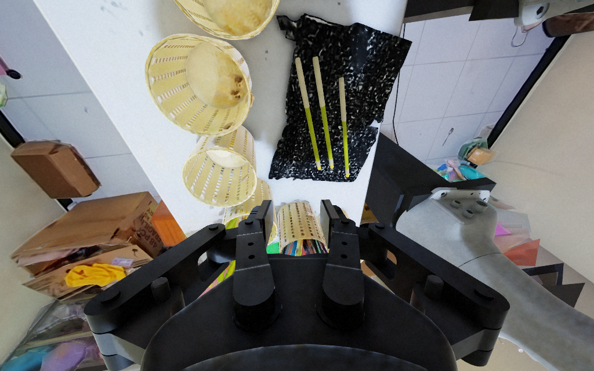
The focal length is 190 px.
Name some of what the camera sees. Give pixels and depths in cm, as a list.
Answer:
- yellow-green stick (298, 59): 24.2 cm
- light tan basket (202, 70): 23.7 cm
- black speckled sheet (367, 69): 26.7 cm

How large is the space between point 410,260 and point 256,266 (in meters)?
0.065

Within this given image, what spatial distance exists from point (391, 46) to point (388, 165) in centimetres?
34.3

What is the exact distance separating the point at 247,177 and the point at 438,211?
1.285 feet

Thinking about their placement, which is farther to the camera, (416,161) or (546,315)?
(416,161)

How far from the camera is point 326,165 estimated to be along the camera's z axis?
13.83 inches

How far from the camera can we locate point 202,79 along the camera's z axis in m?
0.243

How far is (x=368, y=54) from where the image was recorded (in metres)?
0.256

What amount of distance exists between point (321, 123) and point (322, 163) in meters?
0.073

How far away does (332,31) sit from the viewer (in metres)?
0.235

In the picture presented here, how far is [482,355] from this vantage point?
0.204 ft

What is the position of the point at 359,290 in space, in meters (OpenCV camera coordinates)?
(0.018, 0.030, 0.055)

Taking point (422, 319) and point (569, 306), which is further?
point (569, 306)

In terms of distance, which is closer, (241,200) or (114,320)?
(114,320)

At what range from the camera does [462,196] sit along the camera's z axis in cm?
43.2

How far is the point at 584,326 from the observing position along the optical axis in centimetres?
22.8

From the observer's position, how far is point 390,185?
18.69 inches

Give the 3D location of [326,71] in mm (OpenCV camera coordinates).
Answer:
(40, -157, 259)
